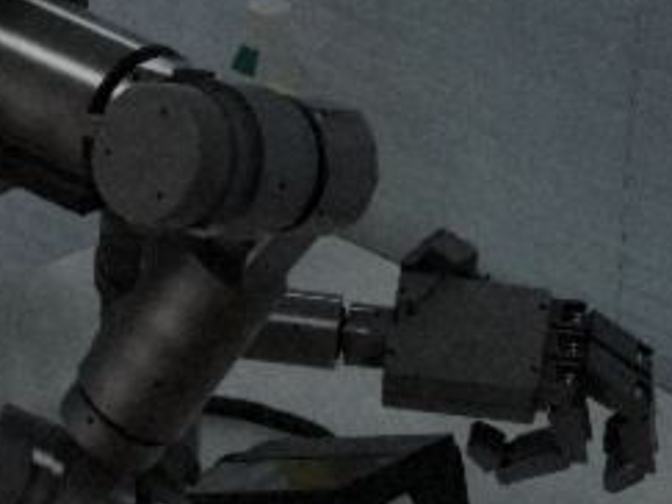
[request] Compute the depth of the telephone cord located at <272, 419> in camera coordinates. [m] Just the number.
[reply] 4.41
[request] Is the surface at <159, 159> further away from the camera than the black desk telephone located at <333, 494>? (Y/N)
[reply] N
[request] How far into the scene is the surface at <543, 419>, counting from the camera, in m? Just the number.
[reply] 4.45
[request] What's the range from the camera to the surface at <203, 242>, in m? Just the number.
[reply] 3.67
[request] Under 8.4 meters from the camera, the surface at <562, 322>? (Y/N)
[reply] Y
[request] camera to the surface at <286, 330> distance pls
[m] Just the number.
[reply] 3.97
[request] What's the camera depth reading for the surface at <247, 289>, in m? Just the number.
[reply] 3.65
